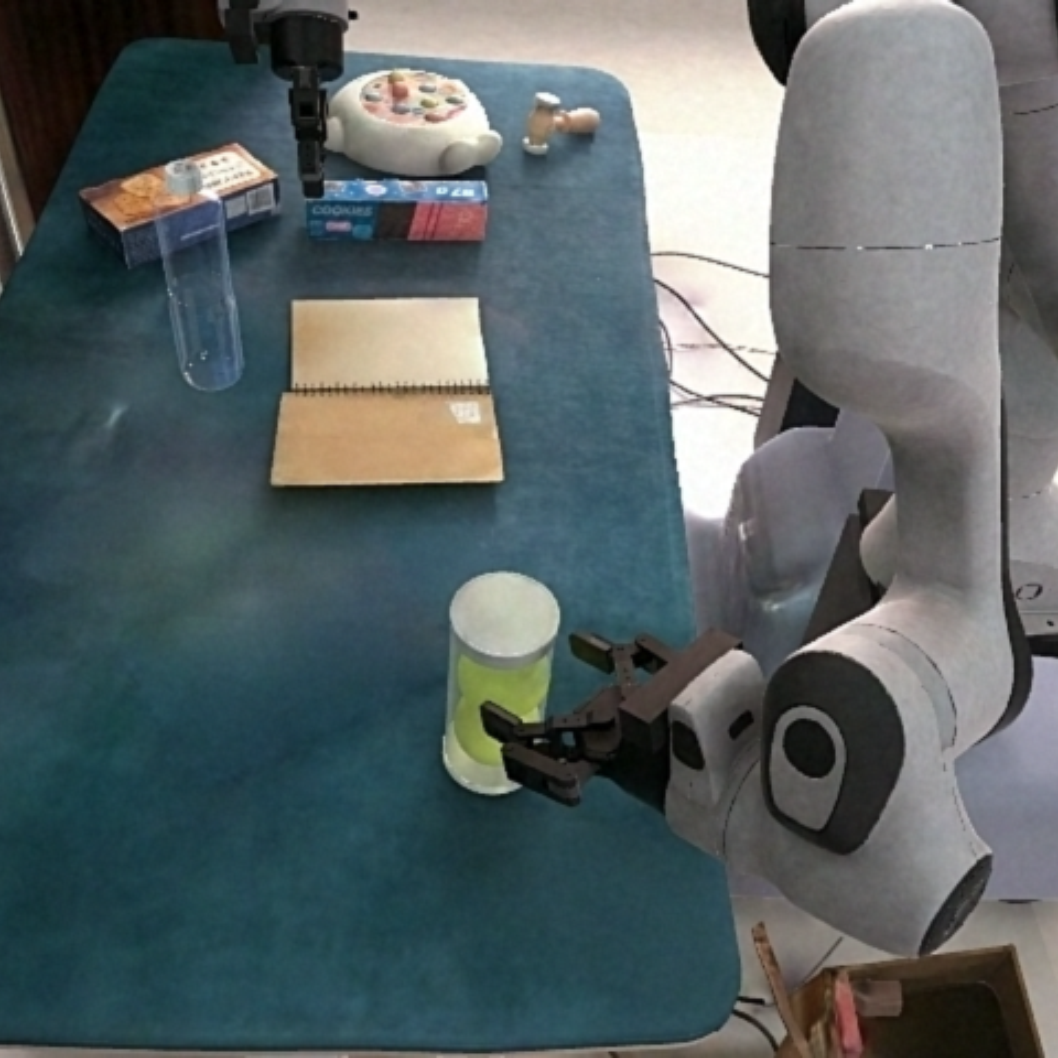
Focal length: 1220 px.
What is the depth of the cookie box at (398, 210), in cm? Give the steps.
Actual span ≈ 20.8 cm
Edge pixels: (306, 210), (486, 210)
Span in the image = 486 − 306 = 180 px
Distance = focal length × actual span / span in the image = 1220 × 20.8 / 180 = 141.0 cm
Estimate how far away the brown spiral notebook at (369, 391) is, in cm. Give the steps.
Actual span ≈ 21.1 cm
Edge pixels: (282, 393), (489, 389)
Span in the image = √((489 − 282)² + (393 − 389)²) = 207 px
Distance = focal length × actual span / span in the image = 1220 × 21.1 / 207 = 124.4 cm
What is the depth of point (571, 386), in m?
1.288
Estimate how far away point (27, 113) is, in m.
1.849
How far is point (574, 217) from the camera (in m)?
1.513
